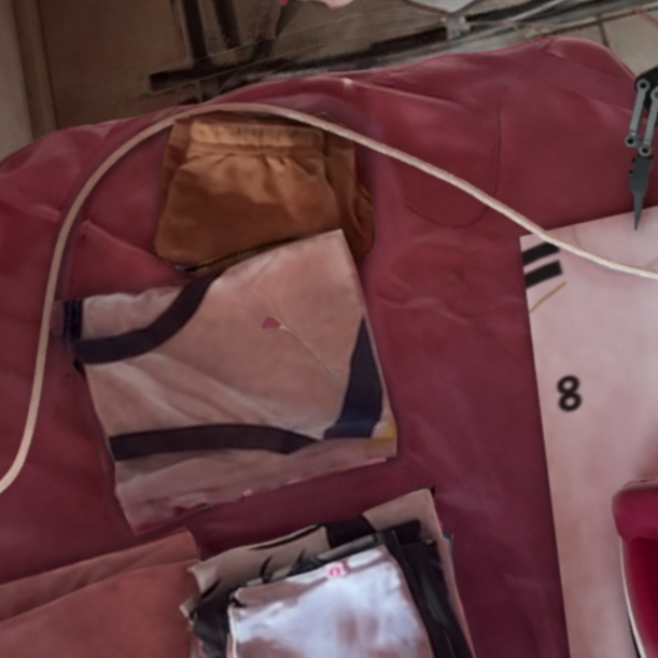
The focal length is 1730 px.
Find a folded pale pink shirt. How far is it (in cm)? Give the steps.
Location: (193, 425)
Endpoints: (96, 417), (373, 334)
Size in the image = sqrt((373 - 96)**2 + (417 - 334)**2) = 289 px
Physical size ~ 22.1 cm
Distance from the camera = focal length * physical size / size in the image = 1730 * 22.1 / 289 = 132.3 cm
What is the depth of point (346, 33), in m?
1.985
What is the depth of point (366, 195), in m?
1.386
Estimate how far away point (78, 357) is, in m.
1.330
